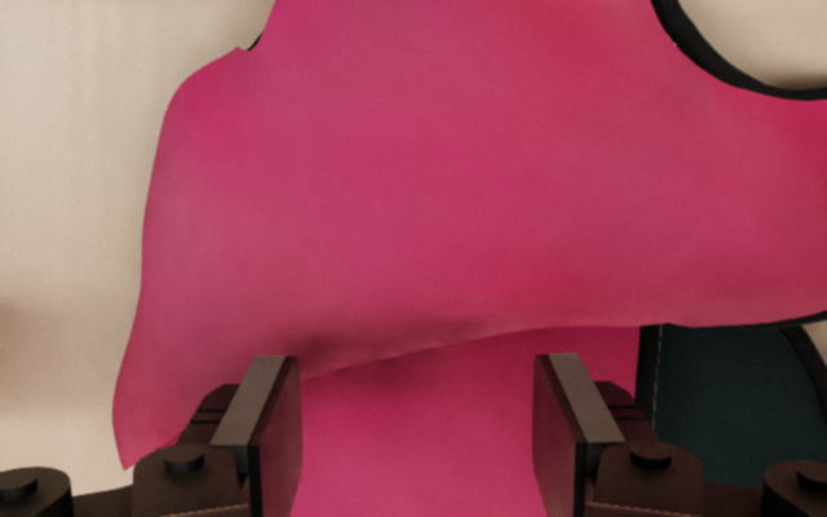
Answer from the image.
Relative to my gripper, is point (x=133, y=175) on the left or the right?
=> Left.
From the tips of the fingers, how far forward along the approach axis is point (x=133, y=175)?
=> About 5.7 centimetres.
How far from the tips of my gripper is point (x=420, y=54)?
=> About 6.4 centimetres.
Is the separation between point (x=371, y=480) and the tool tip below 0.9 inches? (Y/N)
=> N.
